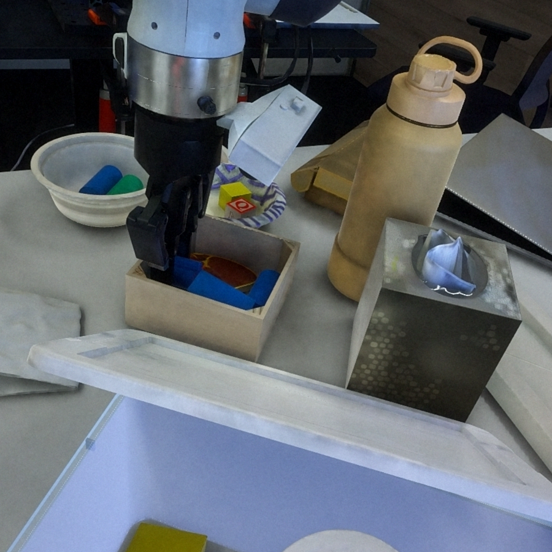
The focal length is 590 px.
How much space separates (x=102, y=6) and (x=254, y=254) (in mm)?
388

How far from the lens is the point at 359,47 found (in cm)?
89.2

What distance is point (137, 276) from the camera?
533mm

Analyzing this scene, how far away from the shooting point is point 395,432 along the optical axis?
42.8 cm

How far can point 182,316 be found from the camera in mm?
540

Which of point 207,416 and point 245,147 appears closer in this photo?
point 207,416

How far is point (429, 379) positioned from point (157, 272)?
0.27 meters

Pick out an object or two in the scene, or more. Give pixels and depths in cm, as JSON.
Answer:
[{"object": "gray tissue box", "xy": [429, 279], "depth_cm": 47.8}, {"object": "yellow block", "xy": [151, 538], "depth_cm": 39.9}, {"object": "white tub lid", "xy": [291, 398], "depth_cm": 44.6}]

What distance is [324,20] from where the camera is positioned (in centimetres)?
94.6

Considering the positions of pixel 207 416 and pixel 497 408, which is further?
pixel 497 408

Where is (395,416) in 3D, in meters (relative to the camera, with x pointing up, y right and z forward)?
(-0.117, 0.100, 0.496)

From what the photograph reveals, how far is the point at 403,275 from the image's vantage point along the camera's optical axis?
1.569 feet

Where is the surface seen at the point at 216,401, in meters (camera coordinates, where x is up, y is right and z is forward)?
(-0.073, -0.034, 0.345)

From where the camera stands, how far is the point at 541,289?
28.60 inches

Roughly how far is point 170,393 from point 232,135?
7.88 inches

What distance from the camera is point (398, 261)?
493 millimetres

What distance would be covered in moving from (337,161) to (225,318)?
1.182 ft

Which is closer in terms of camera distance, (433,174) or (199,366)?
(199,366)
